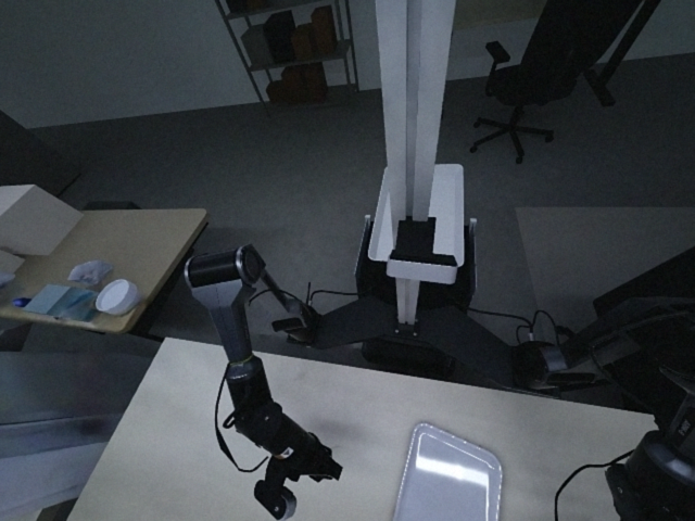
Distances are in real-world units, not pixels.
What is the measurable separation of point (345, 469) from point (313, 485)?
0.09 metres

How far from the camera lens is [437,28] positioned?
128 millimetres

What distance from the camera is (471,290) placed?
0.78m

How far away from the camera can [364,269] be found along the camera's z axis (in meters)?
0.86

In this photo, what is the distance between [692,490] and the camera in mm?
264

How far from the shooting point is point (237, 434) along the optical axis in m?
0.66

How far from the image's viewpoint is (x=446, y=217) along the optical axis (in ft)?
2.86

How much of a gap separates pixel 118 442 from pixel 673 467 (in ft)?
3.82

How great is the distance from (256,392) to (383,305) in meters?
0.45

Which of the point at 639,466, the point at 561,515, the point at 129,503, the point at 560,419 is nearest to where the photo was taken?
the point at 639,466

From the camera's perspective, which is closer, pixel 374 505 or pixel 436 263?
pixel 436 263

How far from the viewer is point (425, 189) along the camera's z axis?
0.741 feet

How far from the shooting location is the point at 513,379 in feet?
1.90

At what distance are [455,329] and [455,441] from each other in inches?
10.19

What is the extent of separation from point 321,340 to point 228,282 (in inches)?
17.08

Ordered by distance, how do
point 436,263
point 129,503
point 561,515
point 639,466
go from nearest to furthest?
point 436,263
point 639,466
point 561,515
point 129,503

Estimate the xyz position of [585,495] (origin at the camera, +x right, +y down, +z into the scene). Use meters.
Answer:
(0.490, 0.483, 0.493)

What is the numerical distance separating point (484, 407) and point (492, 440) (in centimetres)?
6.5

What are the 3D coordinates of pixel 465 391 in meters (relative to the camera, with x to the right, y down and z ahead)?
(0.304, 0.338, 0.619)

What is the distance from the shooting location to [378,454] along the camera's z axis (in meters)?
0.58

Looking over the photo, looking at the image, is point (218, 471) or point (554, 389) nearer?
point (554, 389)

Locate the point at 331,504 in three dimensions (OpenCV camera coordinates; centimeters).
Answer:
(-3.6, 56.3, 55.4)

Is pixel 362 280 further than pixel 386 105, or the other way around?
pixel 362 280
